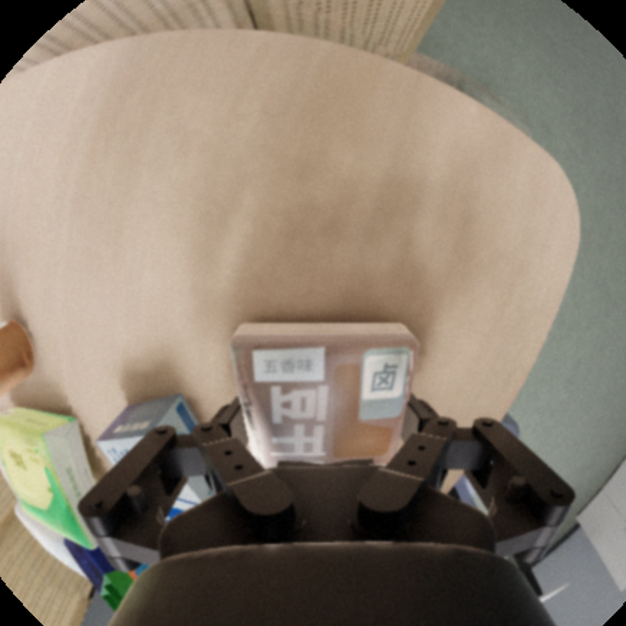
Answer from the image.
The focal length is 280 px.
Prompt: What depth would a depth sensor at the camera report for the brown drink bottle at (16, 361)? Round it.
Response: ~13 centimetres

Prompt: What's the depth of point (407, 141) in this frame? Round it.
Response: ~12 centimetres

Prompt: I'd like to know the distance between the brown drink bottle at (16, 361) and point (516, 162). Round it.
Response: ~38 centimetres

